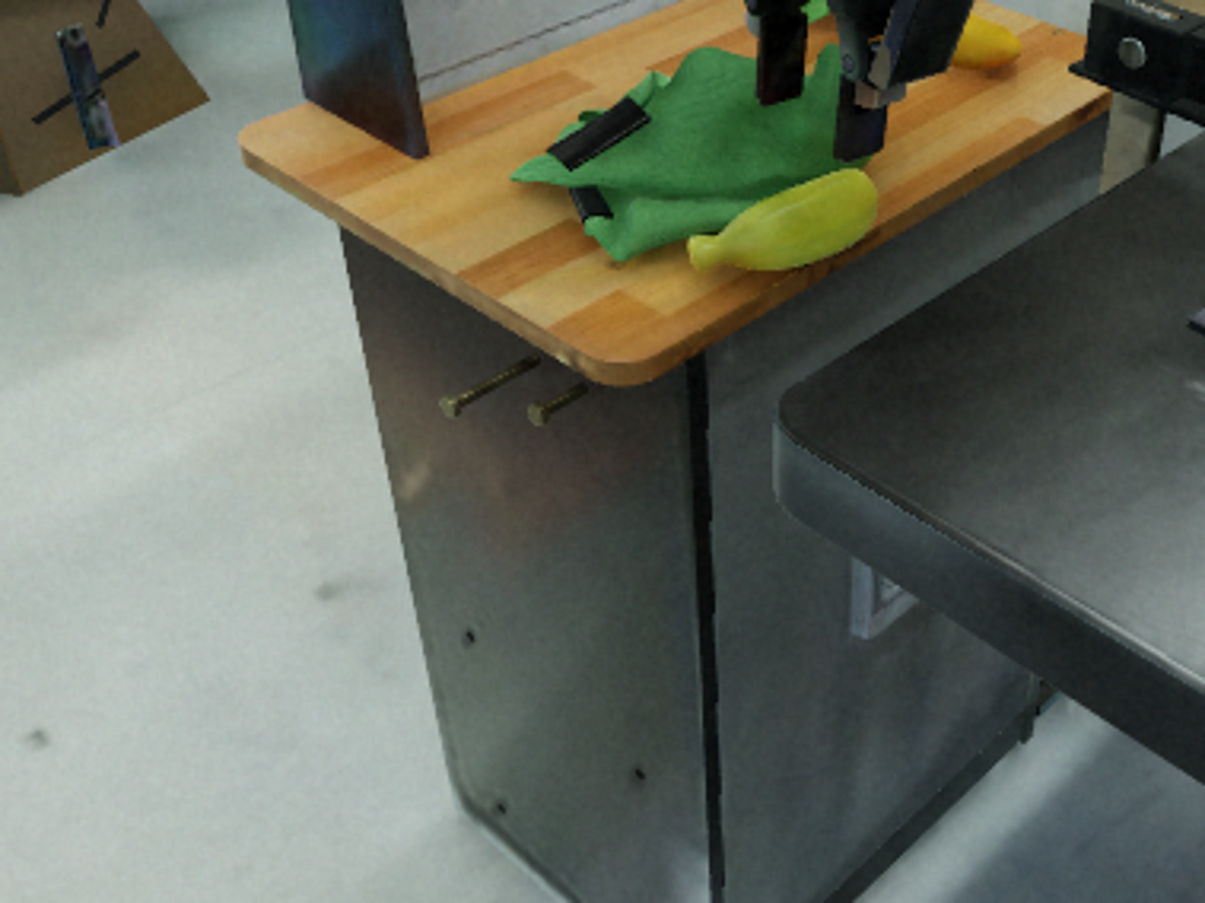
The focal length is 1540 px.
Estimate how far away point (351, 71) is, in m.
0.748
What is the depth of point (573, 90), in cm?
80.7
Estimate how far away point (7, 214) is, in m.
1.801
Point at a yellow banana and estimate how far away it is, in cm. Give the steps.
Position in the image: (831, 208)
Opposite edges: (693, 266), (876, 196)
Size in the image = sqrt((876 - 693)^2 + (266 - 196)^2) = 196 px
Actual size ≈ 8.8 cm
Depth = focal length * actual size / size in the image = 1540 * 8.8 / 196 = 69.1 cm
